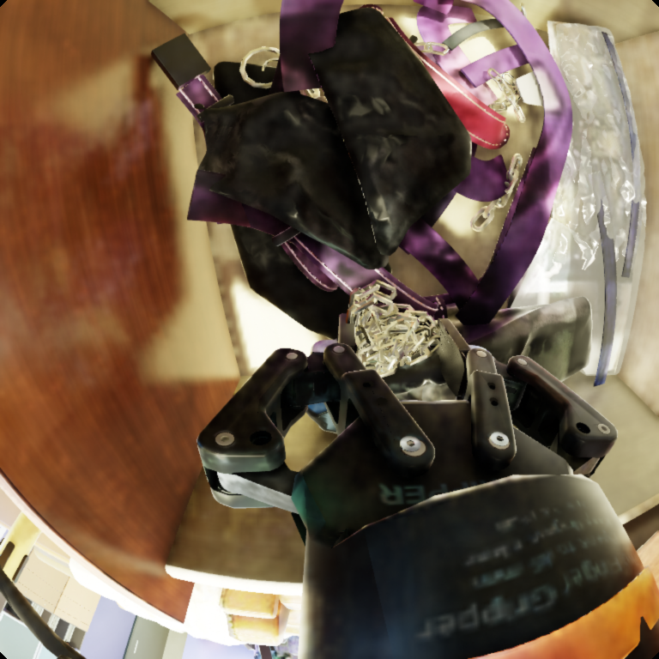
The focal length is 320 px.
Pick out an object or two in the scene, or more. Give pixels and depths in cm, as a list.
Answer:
- metal chain (387,345): 15.6 cm
- black bag (382,87): 10.6 cm

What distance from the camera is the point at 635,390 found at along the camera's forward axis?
16.4 cm

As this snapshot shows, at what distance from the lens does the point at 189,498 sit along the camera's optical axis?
14.7 centimetres

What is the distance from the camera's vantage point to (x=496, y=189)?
0.160 m

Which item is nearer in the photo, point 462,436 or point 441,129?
point 462,436

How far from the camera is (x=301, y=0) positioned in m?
0.079

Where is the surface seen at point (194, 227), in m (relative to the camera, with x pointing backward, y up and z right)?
(-0.184, 0.065, -0.087)

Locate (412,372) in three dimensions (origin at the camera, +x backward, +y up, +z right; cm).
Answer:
(-15.9, -2.2, 4.3)

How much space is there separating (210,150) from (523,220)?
171 millimetres

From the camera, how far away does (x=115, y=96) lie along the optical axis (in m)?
0.091

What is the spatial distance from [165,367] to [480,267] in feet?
0.703

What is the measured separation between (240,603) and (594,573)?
115.3 cm

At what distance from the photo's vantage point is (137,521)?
3.95 inches

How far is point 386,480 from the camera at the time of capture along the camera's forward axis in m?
0.070

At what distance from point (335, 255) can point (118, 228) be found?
10.7cm

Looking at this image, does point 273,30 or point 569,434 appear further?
point 273,30

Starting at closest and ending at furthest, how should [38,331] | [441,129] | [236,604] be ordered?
[38,331], [441,129], [236,604]

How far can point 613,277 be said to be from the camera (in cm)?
15.4
